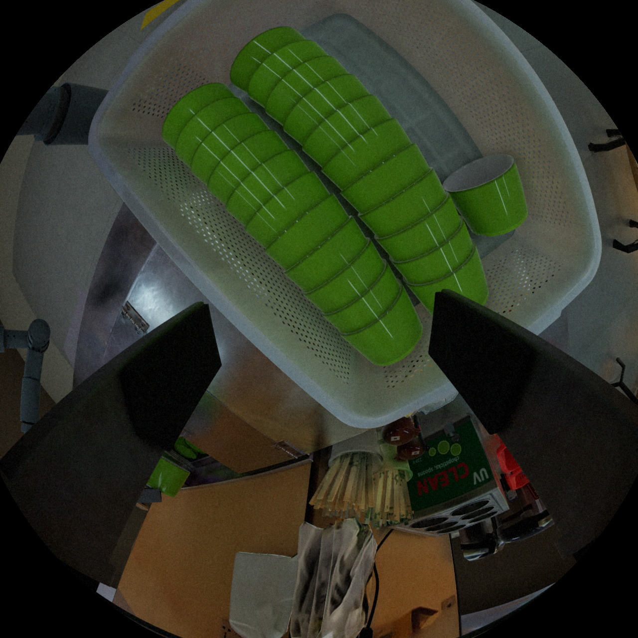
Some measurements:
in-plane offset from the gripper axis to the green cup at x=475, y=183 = 23 centimeters right / 13 centimeters up
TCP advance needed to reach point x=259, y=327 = 13 centimeters
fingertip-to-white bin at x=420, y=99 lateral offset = 14 centimeters right
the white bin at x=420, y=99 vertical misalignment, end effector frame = 25 centimeters up
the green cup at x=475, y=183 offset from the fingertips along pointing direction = 23 centimeters
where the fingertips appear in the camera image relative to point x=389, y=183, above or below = below
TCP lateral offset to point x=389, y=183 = 7 centimeters right
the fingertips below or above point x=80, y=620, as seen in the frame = above
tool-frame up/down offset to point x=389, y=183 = 9 centimeters up
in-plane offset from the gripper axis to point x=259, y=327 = 6 centimeters left / 5 centimeters down
